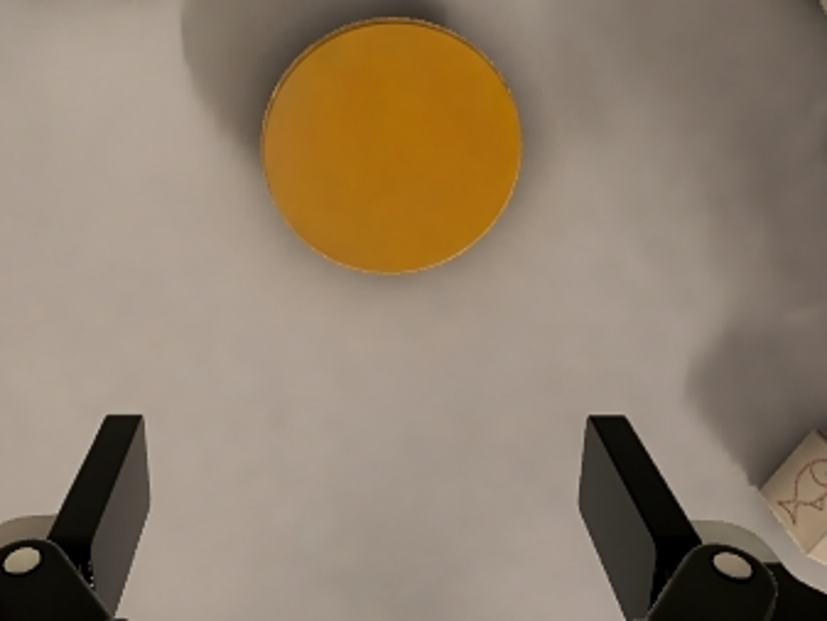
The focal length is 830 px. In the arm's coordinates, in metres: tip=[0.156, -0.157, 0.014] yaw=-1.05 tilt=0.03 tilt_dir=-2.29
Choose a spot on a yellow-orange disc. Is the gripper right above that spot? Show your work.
Yellow-orange disc: pixel (401, 150)
Spot straight below the gripper: (351, 256)
Gap right in the picture ≈ 0.013 m
Gap up in the picture ≈ 0.040 m
Picture right, in the arm's axes = (cos(yaw), sin(yaw)) = (cos(-1.05), sin(-1.05)) = (0.498, -0.867)
Picture up, in the arm's axes = (-sin(yaw), cos(yaw)) = (0.867, 0.498)
Move = gap right * picture right + gap up * picture up = 0.013 * (0.498, -0.867) + 0.040 * (0.867, 0.498) = (0.041, 0.009) m
Goal = tip + move = (0.156, -0.157) + (0.041, 0.009) = (0.197, -0.148) m
Distance to move = sqrt(0.041^2 + 0.009^2) = 0.042 m
Lined up (within 0.02 m)? 0.042 >= 0.02, so no
